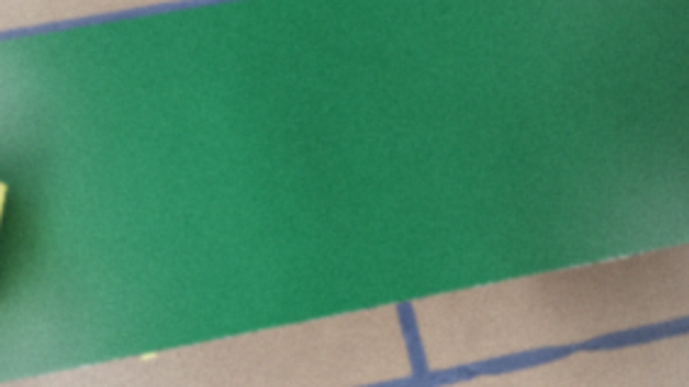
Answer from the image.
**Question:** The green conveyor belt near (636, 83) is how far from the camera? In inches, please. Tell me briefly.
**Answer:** Depth: 11.6 inches.

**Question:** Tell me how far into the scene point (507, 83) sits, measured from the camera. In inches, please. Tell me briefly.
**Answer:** 11.3 inches from the camera.

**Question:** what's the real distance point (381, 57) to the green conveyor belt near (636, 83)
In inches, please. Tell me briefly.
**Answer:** Close to 4.8 inches.

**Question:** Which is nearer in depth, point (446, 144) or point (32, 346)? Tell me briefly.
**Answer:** Going with point (32, 346).

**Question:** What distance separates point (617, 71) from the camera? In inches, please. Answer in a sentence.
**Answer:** Its depth is about 11.6 inches.

